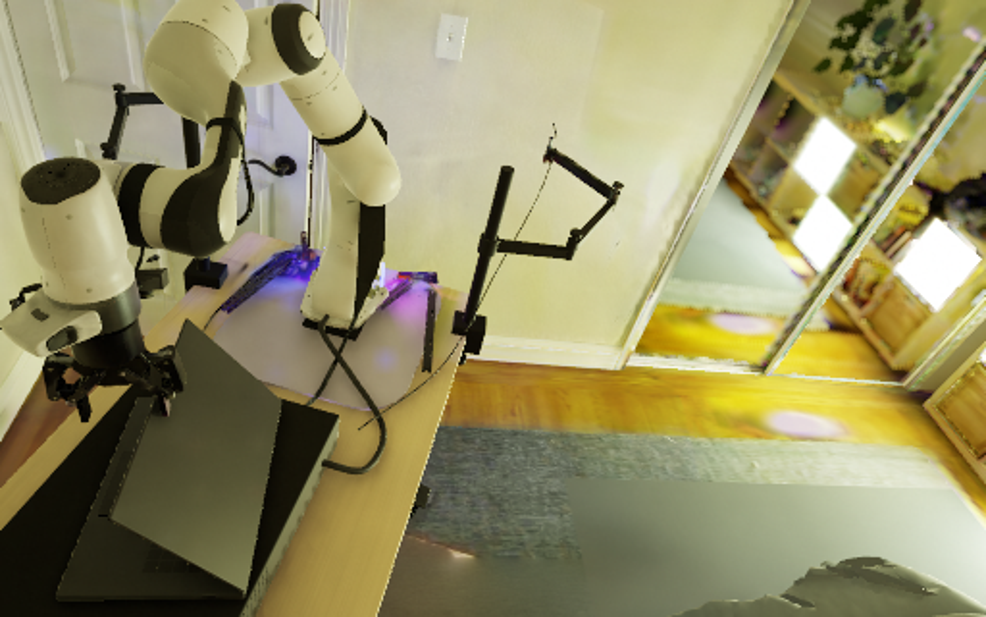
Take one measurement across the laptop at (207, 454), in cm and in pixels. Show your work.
Real size ~ 35.1 cm
Endpoints: (148, 599), (244, 367)
Apparent size = sqrt((244 - 148)**2 + (599 - 367)**2) = 251 px
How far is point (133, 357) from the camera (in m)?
0.749
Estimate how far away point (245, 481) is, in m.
0.933
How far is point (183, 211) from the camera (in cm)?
69.2
